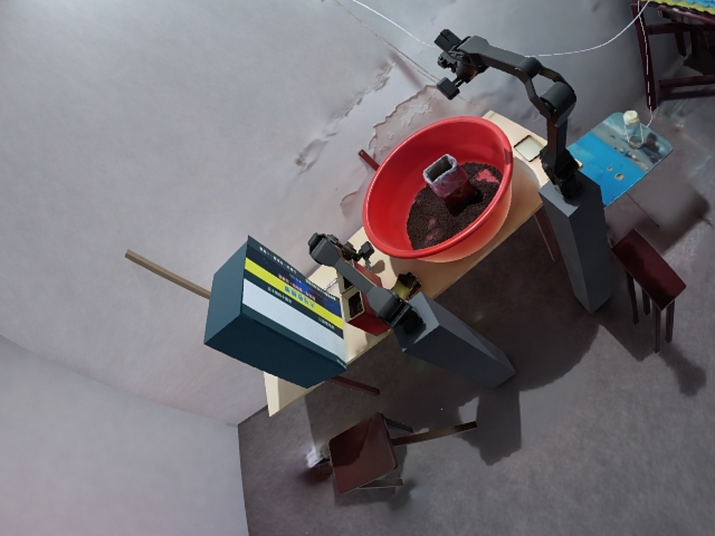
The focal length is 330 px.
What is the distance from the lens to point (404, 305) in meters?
0.93

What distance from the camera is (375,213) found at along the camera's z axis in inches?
52.42

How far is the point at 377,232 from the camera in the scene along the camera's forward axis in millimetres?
1248

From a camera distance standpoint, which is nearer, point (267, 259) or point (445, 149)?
point (267, 259)

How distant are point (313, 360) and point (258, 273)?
0.38 m

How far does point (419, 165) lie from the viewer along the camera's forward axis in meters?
1.40

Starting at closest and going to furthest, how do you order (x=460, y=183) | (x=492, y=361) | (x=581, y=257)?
(x=581, y=257) → (x=460, y=183) → (x=492, y=361)

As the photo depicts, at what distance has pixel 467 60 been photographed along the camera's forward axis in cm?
62.4

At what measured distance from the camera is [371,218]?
50.94 inches

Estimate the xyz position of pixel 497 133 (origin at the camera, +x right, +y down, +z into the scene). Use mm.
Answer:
(485, -465, 988)

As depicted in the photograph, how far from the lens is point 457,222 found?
1203 millimetres

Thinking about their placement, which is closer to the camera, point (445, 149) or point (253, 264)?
point (253, 264)

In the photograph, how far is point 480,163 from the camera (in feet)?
4.12

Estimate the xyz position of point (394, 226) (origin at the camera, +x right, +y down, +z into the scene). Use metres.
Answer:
(0.160, -0.179, 1.378)

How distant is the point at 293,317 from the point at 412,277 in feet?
1.56

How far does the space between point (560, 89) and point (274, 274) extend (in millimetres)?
1043

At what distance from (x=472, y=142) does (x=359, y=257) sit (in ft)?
2.23
